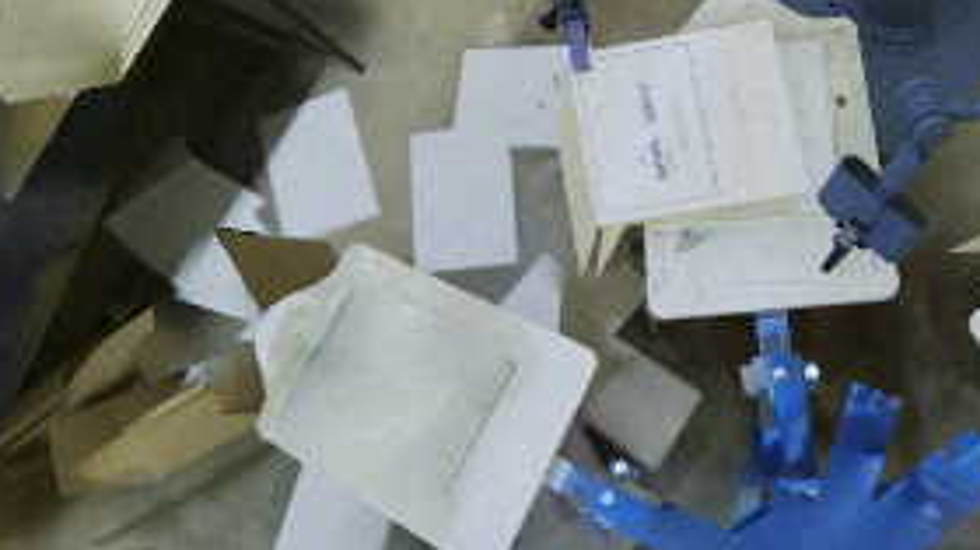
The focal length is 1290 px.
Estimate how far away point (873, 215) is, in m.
1.890
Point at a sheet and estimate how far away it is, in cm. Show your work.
Location: (169, 229)
Edges: (142, 255), (220, 173)
Apparent size = sqrt((220 - 142)^2 + (255 - 173)^2) = 113 px
Real size: about 28.9 cm
Depth = focal length * real size / apparent size = 1290 * 28.9 / 113 = 329.9 cm
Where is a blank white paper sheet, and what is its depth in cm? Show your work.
Location: (460, 197)
Edges: (460, 140), (465, 266)
Apparent size = sqrt((465 - 460)^2 + (266 - 140)^2) = 126 px
Real size: about 31.8 cm
Depth = focal length * real size / apparent size = 1290 * 31.8 / 126 = 325.6 cm
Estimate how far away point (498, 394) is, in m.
2.078
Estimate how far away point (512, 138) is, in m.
3.193
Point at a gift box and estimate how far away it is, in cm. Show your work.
Location: (698, 103)
Edges: (651, 41), (691, 213)
Apparent size = sqrt((691 - 651)^2 + (213 - 41)^2) = 177 px
Real size: about 29.5 cm
Depth = focal length * real size / apparent size = 1290 * 29.5 / 177 = 215.0 cm
